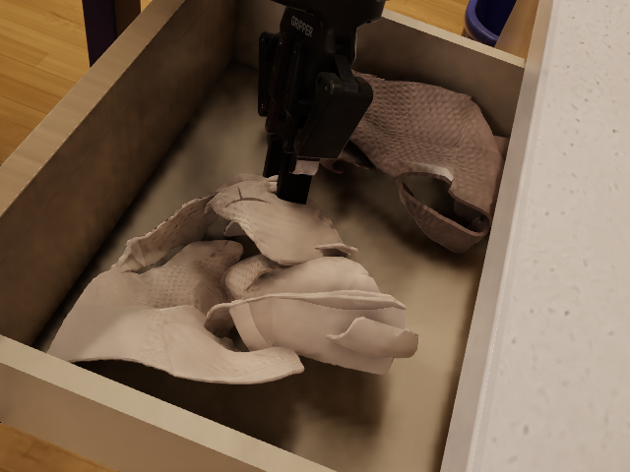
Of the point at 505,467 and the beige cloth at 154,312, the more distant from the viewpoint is the beige cloth at 154,312.
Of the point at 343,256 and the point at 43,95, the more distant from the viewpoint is the point at 43,95.
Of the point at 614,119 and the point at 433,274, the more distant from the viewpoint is the point at 433,274.
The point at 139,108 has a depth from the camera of forty-three centimetres.
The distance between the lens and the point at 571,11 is forty-four centimetres.
